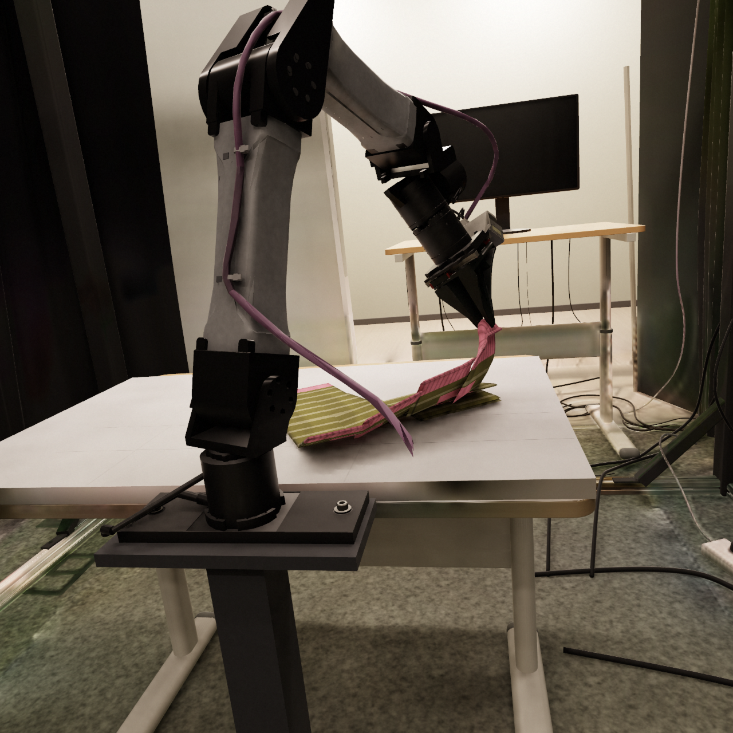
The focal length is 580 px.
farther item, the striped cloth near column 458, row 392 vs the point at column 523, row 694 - The point at column 523, row 694
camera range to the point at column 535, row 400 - 0.795 m
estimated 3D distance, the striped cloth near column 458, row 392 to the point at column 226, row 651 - 0.395 m
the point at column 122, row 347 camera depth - 2.079 m
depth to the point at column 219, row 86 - 0.491 m
